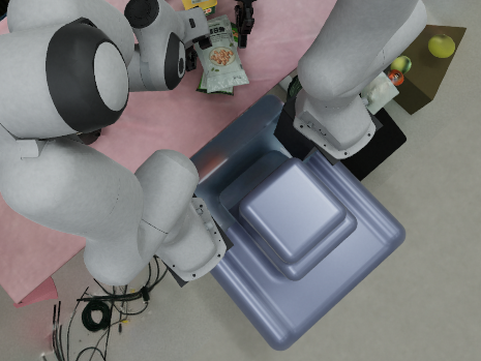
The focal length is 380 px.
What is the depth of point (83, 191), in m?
0.41
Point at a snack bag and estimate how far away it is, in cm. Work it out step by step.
Pixel: (220, 66)
Edges: (199, 59), (236, 49)
Span in pixels = √((236 - 199)² + (59 - 49)²) = 38 px
Physical span ≈ 10.6 cm
Depth = focal length × physical span / span in pixels = 380 × 10.6 / 38 = 106.0 cm
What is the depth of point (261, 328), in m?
1.25
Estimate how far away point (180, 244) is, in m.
0.86
